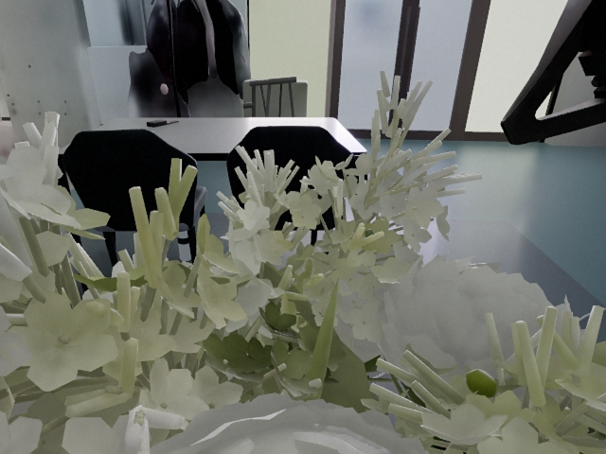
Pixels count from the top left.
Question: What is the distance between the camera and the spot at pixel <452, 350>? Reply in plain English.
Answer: The estimated depth of the spot at pixel <452, 350> from the camera is 7.8 centimetres.

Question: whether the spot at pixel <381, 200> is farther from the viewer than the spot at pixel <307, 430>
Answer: Yes.

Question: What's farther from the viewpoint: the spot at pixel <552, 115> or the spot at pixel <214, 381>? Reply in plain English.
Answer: Between the spot at pixel <552, 115> and the spot at pixel <214, 381>, the greater distance from the camera belongs to the spot at pixel <552, 115>.

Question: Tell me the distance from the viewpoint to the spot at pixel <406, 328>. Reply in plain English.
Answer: In this image, the depth of the spot at pixel <406, 328> is roughly 8.6 centimetres.

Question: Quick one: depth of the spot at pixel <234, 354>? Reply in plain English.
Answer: The distance between the lens and the spot at pixel <234, 354> is 7.0 centimetres.

